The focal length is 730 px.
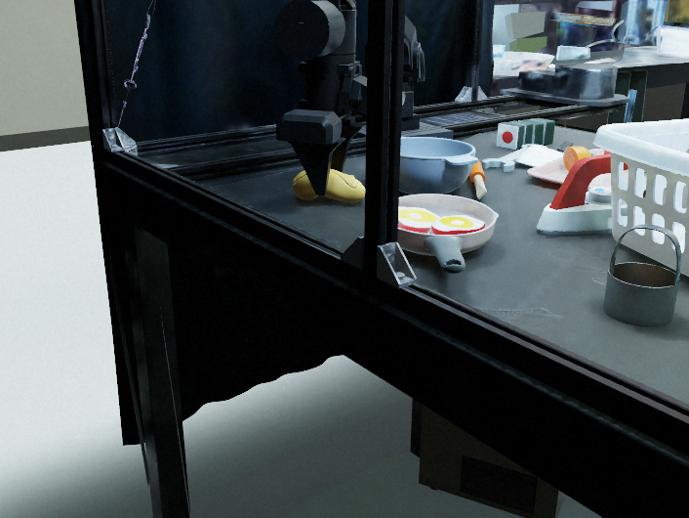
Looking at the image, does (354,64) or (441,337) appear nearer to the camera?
(441,337)

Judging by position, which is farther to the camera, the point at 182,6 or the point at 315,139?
the point at 182,6

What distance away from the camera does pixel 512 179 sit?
37.93 inches

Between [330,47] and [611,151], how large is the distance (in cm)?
28.9

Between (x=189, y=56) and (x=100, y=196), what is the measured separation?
253mm

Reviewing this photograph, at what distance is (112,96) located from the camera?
1024mm

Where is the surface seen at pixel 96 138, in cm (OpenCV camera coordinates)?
(-35.9, -17.4, 105.1)

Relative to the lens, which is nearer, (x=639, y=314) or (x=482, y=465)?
(x=639, y=314)

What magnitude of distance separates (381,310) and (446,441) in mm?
942

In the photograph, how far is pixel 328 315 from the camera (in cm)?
70.4

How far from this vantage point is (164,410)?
1.161 meters

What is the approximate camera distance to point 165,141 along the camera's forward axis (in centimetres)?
109.3

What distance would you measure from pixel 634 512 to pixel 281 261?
0.373 m

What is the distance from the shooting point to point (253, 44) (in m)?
1.183

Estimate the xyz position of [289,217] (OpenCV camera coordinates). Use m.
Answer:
(-0.061, -0.046, 0.805)

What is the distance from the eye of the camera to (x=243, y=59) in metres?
1.179

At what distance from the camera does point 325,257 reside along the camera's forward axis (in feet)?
2.131

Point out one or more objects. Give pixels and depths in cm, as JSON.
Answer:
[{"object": "grey wrench", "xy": [508, 160], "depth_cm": 101.6}, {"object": "metal container", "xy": [649, 291], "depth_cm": 54.1}]
